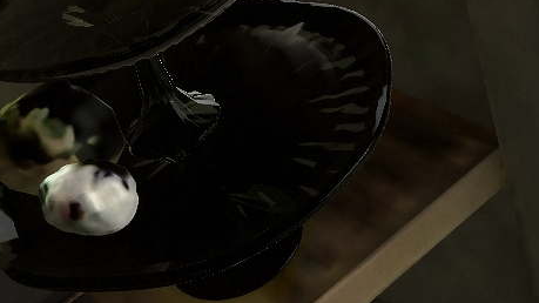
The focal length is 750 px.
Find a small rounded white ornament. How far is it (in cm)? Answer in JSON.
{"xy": [115, 201], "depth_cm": 43.9}
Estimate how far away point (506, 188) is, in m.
0.613
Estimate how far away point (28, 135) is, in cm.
47.7
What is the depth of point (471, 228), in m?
0.698
